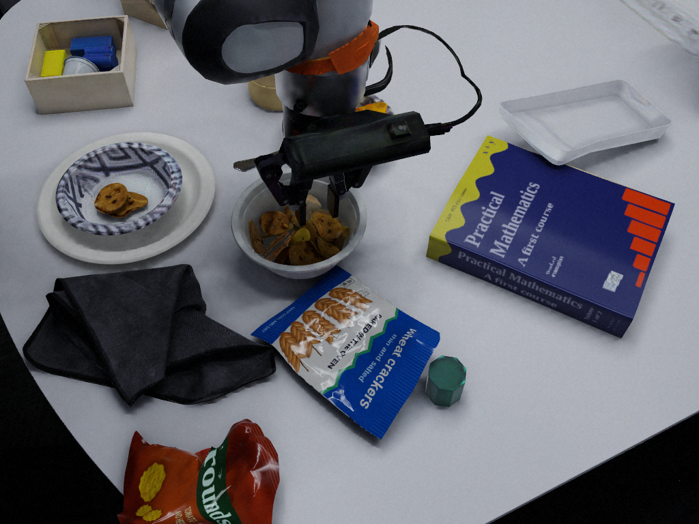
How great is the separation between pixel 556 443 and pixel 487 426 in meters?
0.070

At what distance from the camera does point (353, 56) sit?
621 millimetres

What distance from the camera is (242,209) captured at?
82.8 centimetres

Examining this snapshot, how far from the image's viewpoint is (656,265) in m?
0.849

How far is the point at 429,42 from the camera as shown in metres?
1.100

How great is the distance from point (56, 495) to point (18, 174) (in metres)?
0.771

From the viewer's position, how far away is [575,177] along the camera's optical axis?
2.852ft

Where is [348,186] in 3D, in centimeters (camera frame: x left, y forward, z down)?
(0.1, 80.0, -8.5)

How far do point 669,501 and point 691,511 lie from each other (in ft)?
0.140

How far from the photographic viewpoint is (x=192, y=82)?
1.045 metres

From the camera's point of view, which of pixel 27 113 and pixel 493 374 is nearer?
pixel 493 374

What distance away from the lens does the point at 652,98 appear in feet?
3.358

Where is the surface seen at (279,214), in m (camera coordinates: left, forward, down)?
(0.086, 0.867, -0.058)

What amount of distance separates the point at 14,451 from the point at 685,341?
130.5cm

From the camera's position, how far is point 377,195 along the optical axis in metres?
0.915

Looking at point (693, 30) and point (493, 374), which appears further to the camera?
point (693, 30)

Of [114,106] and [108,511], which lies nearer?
[114,106]

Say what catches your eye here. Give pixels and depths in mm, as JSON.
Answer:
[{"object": "blue book", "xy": [596, 245], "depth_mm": 808}, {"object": "green block", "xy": [446, 389], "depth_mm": 711}, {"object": "plastic tray", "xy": [569, 123], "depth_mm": 950}, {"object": "dark grey towel", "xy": [127, 312], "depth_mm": 773}, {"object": "brown snack", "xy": [336, 233], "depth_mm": 831}]
